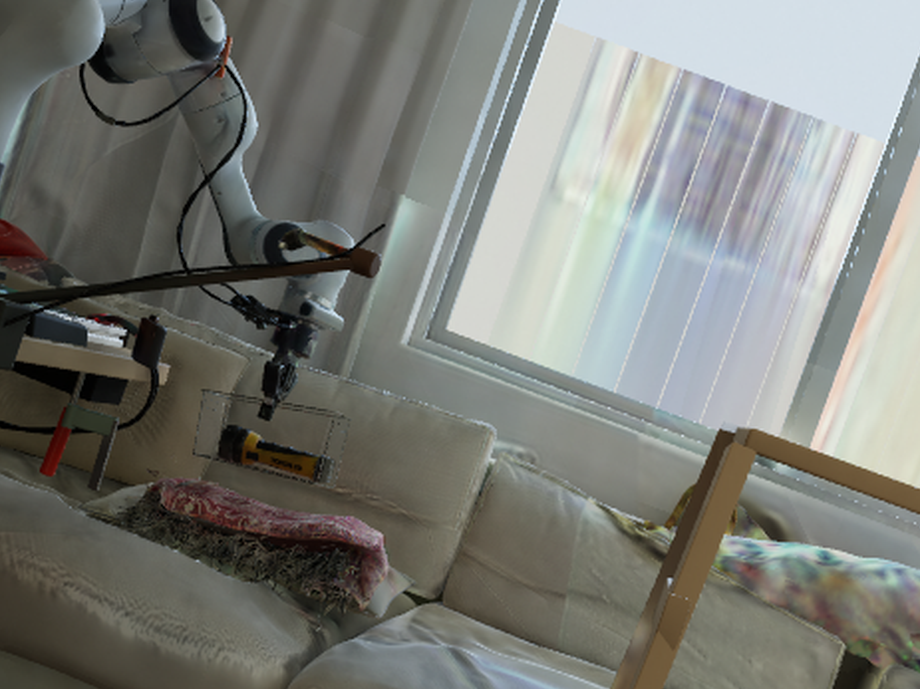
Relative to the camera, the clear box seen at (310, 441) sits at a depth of 7.3 ft.
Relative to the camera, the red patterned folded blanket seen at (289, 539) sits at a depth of 7.3 ft.
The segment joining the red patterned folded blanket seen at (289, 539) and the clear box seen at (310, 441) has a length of 0.6 ft.
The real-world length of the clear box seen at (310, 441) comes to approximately 0.8 ft.
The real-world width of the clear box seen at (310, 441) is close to 0.4 ft.
